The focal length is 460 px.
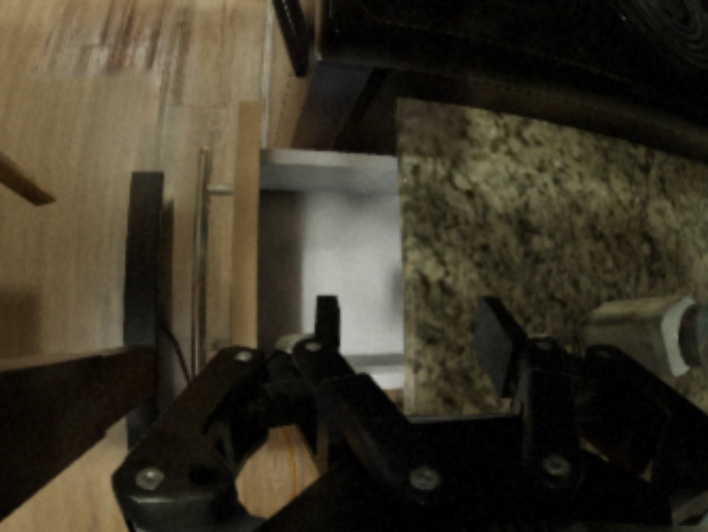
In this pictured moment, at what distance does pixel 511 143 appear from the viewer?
0.35 m

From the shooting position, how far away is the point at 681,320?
0.25 meters

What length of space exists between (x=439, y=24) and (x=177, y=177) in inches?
38.13

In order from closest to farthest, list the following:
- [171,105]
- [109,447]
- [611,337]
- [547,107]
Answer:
[611,337]
[547,107]
[109,447]
[171,105]

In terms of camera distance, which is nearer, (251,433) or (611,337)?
(251,433)

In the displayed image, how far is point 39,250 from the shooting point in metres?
0.99

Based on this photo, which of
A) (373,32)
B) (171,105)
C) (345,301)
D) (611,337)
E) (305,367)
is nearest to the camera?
(305,367)

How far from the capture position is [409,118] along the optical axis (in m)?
0.33

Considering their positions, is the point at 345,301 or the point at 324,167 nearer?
the point at 324,167

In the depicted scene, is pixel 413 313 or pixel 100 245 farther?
pixel 100 245

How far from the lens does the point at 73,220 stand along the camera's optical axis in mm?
1020

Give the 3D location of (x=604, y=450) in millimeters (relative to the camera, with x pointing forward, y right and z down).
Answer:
(114, 74, 54)

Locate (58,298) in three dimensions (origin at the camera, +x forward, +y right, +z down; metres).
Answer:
(0.985, -0.744, 0.083)

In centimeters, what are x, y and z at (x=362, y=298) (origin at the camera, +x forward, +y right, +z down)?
(42.2, 0.8, 3.0)

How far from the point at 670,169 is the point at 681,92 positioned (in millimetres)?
89

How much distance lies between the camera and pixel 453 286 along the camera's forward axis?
1.056 ft

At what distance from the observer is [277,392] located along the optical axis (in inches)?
4.55

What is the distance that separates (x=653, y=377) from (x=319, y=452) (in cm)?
9.4

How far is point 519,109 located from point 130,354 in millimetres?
689

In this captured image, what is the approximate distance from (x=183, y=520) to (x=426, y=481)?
0.04m

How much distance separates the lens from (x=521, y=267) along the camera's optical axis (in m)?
0.34

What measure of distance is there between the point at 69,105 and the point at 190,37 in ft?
1.32

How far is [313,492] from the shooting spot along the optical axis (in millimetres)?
78
